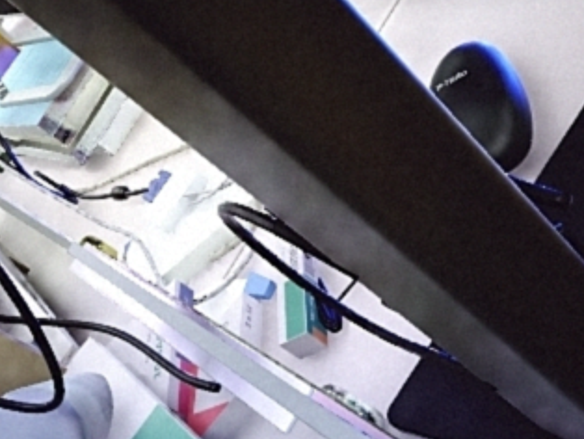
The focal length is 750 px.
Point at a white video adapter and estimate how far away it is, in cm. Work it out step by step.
Position in the image: (183, 181)
Opposite edges: (150, 221), (189, 167)
Size in pixels = √((189 − 150)² + (221 − 167)²) = 67 px
Physical size ≈ 5.6 cm
Distance = focal length × physical size ÷ size in pixels = 750 × 5.6 ÷ 67 = 62.7 cm
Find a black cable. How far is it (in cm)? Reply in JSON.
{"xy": [276, 226], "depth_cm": 26.3}
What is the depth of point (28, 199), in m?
0.971
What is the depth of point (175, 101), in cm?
17.5
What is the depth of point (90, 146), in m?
0.834
